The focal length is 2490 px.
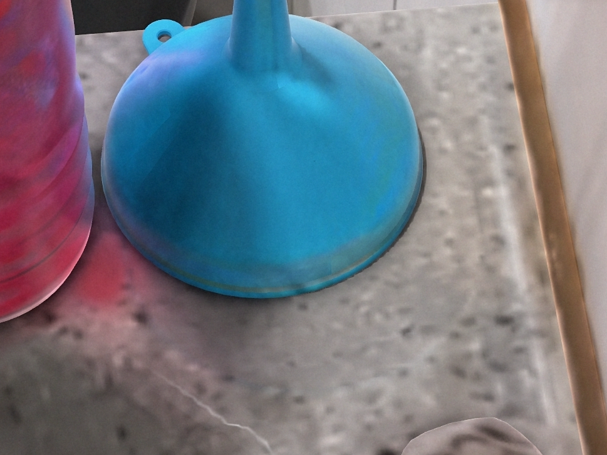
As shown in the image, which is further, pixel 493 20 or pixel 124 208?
pixel 493 20

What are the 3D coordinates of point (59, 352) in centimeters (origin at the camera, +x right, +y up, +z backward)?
(-5.6, -2.9, -57.7)

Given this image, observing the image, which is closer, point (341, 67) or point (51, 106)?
point (51, 106)

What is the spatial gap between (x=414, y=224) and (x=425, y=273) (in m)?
0.014

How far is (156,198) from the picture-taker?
1.885 ft

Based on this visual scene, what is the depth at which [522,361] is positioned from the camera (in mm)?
571

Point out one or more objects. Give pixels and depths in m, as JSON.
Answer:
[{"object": "blue funnel", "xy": [289, 132], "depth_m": 0.564}]

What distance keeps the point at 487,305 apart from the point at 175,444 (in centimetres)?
7.9

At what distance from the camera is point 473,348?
0.573m

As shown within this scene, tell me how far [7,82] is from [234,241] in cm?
8.9

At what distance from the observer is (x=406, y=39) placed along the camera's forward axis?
621 millimetres

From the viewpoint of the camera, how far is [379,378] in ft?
1.864

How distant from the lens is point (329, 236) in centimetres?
57.2

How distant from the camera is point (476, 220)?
0.592 m

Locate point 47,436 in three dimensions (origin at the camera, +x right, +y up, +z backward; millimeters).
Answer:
(-61, -50, -593)

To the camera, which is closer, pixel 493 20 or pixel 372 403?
pixel 372 403

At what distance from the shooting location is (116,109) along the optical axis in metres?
0.593

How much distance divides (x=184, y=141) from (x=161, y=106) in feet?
0.039
